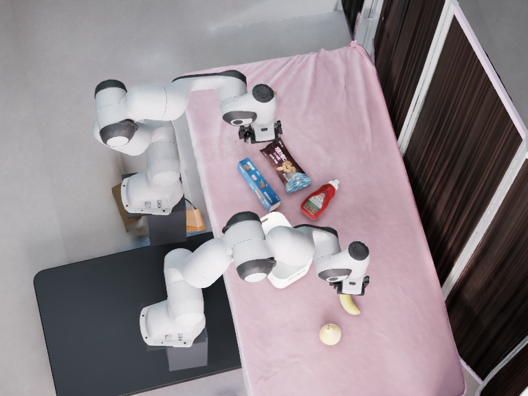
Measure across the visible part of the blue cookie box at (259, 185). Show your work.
Physical size ≈ 21.6 cm
Endpoints: (241, 160), (276, 208)
Size in pixels = sqrt((276 - 241)^2 + (208 - 160)^2) = 59 px
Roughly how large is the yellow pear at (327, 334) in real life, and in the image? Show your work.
Physical size ≈ 7.4 cm
Endpoints: (319, 334), (340, 334)
Size in pixels = 340 - 319 = 21 px
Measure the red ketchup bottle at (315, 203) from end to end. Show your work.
Physical size ≈ 14.8 cm
Endpoints: (305, 214), (333, 186)
Size in pixels = sqrt((333 - 305)^2 + (214 - 186)^2) = 40 px
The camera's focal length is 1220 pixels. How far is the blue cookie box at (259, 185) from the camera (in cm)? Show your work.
Distance from the camera = focal length * physical size / size in pixels = 1220 * 21.6 / 59 = 446.6 cm
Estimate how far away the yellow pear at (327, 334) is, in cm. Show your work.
Distance from the camera = focal length * physical size / size in pixels = 1220 * 7.4 / 21 = 429.9 cm
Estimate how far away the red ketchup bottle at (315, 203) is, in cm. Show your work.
Distance from the camera = focal length * physical size / size in pixels = 1220 * 14.8 / 40 = 451.4 cm
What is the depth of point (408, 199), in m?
4.429
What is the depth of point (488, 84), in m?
3.670
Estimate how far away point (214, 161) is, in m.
4.453
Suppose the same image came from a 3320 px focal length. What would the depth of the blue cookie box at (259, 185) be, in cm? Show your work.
Distance from the camera = focal length * physical size / size in pixels = 3320 * 21.6 / 59 = 1215.5 cm
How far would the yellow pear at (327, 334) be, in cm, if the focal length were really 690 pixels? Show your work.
Distance from the camera = focal length * physical size / size in pixels = 690 * 7.4 / 21 = 243.1 cm
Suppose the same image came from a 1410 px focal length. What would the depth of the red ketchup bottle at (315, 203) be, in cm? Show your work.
Distance from the camera = focal length * physical size / size in pixels = 1410 * 14.8 / 40 = 521.7 cm
